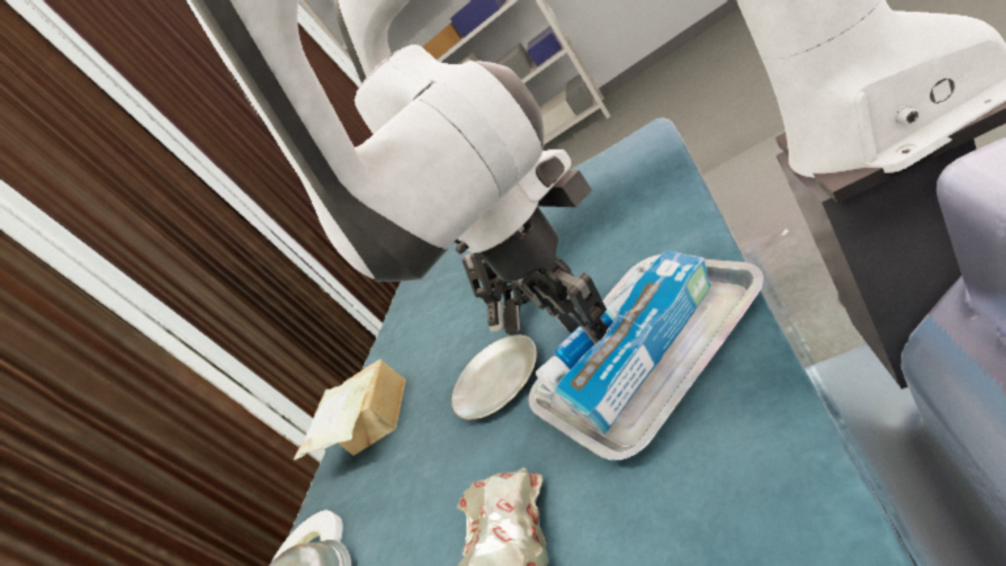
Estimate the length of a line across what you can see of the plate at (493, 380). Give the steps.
Physical span ≈ 13.8 cm
Edge pixels: (456, 415), (531, 339)
Span in pixels = √((531 − 456)² + (415 − 339)²) = 107 px
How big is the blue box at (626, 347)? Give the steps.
Physical span ≈ 20.7 cm
Edge pixels: (576, 415), (695, 256)
Span in pixels = √((695 − 576)² + (415 − 256)²) = 199 px
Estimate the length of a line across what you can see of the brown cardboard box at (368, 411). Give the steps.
Physical span ≈ 13.7 cm
Edge pixels: (360, 450), (379, 359)
Span in pixels = √((379 − 360)² + (450 − 359)²) = 93 px
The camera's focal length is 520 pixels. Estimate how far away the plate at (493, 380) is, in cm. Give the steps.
Depth = focal length × physical span / span in pixels = 520 × 13.8 / 107 = 67.1 cm
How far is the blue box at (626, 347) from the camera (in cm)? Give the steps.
Depth = focal length × physical span / span in pixels = 520 × 20.7 / 199 = 54.1 cm
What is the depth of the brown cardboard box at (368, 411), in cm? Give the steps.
Depth = focal length × physical span / span in pixels = 520 × 13.7 / 93 = 76.6 cm
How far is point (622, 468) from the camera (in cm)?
46.3
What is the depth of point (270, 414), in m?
0.879
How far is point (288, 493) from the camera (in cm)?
84.1
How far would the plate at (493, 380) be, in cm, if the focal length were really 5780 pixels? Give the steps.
Depth = focal length × physical span / span in pixels = 5780 × 13.8 / 107 = 745.5 cm
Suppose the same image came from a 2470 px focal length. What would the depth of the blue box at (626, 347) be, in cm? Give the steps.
Depth = focal length × physical span / span in pixels = 2470 × 20.7 / 199 = 256.9 cm
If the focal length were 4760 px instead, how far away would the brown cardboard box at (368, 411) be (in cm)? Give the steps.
Depth = focal length × physical span / span in pixels = 4760 × 13.7 / 93 = 701.2 cm
